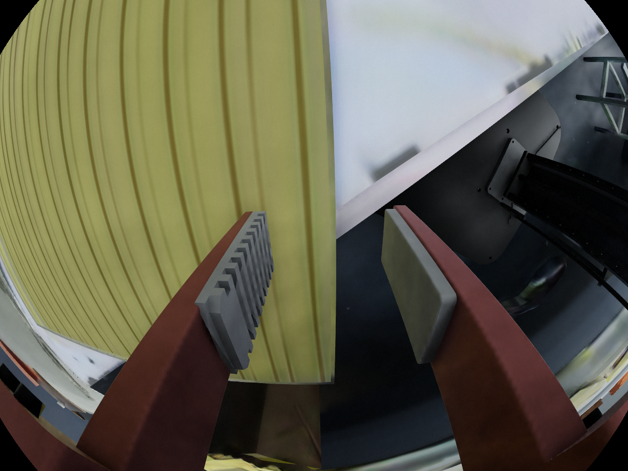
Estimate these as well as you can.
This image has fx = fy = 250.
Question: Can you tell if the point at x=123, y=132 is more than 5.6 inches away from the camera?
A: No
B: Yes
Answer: A

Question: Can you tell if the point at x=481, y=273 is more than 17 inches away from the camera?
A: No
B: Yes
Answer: B

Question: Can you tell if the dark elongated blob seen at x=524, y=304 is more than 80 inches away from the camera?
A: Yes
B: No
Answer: B

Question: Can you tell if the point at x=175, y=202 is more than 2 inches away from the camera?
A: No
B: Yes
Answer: B

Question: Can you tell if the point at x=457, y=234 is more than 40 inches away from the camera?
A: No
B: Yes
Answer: A

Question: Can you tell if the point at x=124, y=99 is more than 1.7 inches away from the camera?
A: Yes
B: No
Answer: A

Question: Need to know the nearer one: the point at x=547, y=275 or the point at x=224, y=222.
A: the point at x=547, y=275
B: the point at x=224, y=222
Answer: B

